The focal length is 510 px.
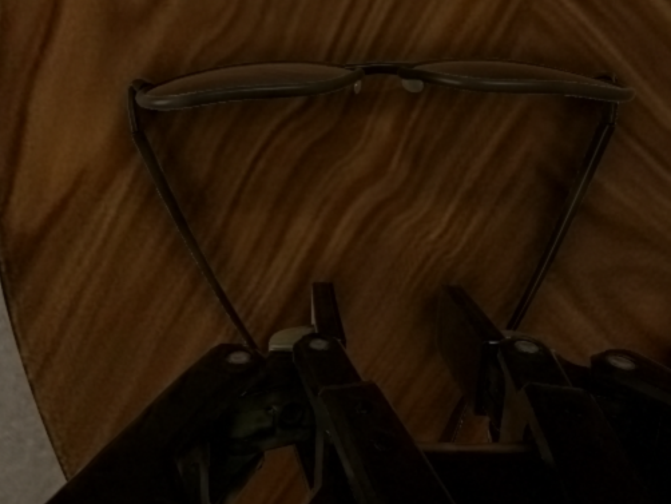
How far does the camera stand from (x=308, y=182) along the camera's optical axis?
16.0 cm

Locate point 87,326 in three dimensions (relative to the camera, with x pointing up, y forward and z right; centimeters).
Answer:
(-2.5, 16.8, -8.3)

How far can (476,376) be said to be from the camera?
0.456 feet

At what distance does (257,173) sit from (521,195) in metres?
0.085

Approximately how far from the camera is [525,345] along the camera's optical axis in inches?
5.02

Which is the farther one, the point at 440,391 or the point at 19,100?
the point at 440,391

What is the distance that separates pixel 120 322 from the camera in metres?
0.169

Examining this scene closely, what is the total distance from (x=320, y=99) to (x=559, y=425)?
10.4 centimetres

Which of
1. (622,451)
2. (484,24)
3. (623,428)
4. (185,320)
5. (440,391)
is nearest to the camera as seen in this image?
(622,451)

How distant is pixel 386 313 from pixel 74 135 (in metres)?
0.115

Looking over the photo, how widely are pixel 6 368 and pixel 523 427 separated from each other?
0.792 m

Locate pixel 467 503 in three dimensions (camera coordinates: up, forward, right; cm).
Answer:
(-3.8, 8.6, 2.0)

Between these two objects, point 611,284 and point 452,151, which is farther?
point 611,284

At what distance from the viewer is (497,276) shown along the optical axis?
0.588ft

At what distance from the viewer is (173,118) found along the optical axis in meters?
0.148

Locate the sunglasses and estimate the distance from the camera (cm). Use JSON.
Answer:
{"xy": [259, 78], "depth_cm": 12.0}

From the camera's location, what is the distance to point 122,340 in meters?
0.171

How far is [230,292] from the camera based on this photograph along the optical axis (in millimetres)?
170
